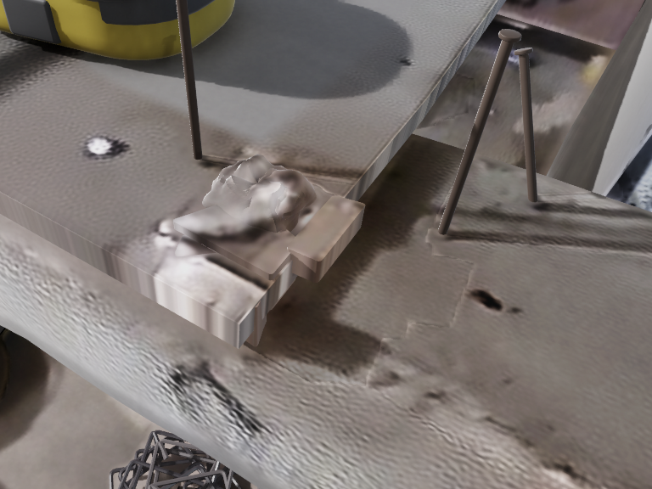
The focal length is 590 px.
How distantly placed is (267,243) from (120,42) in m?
0.091

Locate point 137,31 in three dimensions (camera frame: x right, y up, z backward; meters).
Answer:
(-0.058, 0.066, -0.178)

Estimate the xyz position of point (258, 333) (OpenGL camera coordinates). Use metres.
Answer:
(-0.016, -0.021, -0.136)

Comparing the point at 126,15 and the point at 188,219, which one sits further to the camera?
the point at 126,15

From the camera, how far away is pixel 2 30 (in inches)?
7.56

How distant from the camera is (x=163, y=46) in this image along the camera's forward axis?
0.185m

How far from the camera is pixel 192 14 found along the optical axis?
0.184 metres

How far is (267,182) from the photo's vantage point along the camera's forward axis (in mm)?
146

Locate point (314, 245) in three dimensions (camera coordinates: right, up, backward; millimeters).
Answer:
(-3, 0, -136)

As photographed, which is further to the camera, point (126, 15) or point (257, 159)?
point (126, 15)

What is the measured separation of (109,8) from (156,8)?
0.044 ft

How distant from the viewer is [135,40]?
18.0 cm

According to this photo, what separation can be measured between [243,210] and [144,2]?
0.078 metres

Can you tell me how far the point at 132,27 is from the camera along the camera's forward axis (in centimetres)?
17.7

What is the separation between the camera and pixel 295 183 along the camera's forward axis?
147 mm

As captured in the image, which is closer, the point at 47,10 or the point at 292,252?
the point at 292,252

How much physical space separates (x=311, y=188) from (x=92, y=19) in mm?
91

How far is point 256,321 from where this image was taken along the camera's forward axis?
0.131 metres

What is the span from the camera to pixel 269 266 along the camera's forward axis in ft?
0.434
